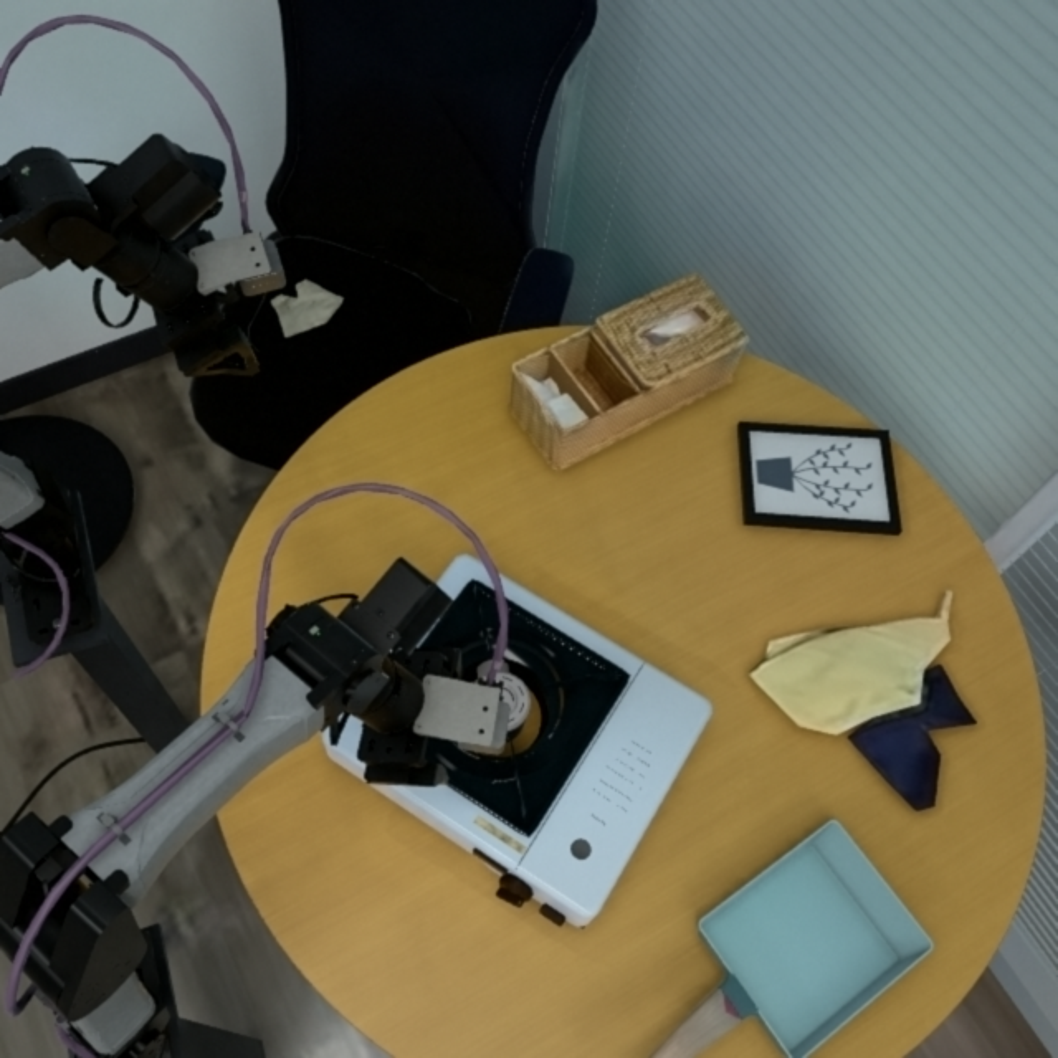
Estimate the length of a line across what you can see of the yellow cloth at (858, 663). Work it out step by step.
Physical size ≈ 11.6 cm
Edges: (848, 626), (874, 717)
Size in pixels = √((874 - 848)² + (717 - 626)²) = 95 px
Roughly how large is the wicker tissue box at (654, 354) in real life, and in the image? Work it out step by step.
Physical size ≈ 32.1 cm
Edges: (520, 424), (732, 315)
Size in pixels = √((732 - 520)² + (424 - 315)²) = 238 px
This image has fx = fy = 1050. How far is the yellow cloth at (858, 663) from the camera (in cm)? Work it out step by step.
Depth = focal length · physical size / size in pixels = 1050 · 11.6 / 95 = 128.2 cm
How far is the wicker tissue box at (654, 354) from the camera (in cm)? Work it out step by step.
Depth = focal length · physical size / size in pixels = 1050 · 32.1 / 238 = 141.6 cm
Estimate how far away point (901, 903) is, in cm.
111.0
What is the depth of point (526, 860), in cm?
105.6
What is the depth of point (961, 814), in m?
1.199
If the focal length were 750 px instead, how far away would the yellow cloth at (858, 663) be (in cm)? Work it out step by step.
Depth = focal length · physical size / size in pixels = 750 · 11.6 / 95 = 91.6 cm
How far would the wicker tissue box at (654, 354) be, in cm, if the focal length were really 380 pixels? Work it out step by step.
Depth = focal length · physical size / size in pixels = 380 · 32.1 / 238 = 51.3 cm
